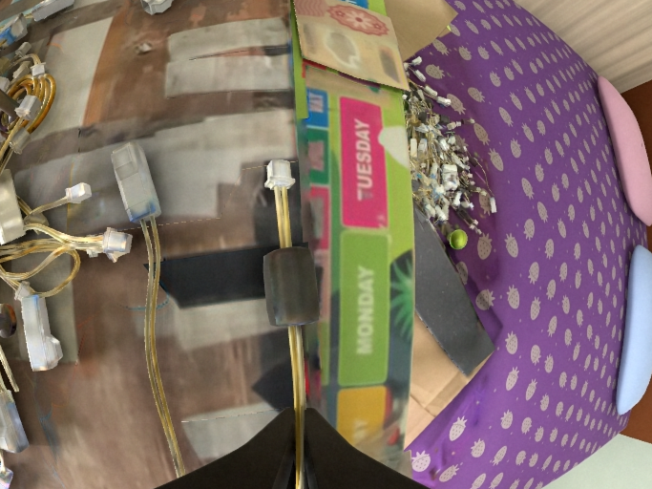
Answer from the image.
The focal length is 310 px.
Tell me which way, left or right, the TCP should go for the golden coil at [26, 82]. Left.
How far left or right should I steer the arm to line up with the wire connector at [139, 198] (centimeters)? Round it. 5 centimeters to the left.
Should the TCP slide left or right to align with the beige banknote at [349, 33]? Right.
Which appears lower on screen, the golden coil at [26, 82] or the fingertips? The fingertips.
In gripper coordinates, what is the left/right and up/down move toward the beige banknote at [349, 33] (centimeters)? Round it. 3 centimeters to the right, then 17 centimeters up.
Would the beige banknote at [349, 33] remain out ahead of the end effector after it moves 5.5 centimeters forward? Yes.
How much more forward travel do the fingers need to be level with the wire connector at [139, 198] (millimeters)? 16 millimeters.
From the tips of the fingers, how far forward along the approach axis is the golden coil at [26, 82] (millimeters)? 19 millimeters.
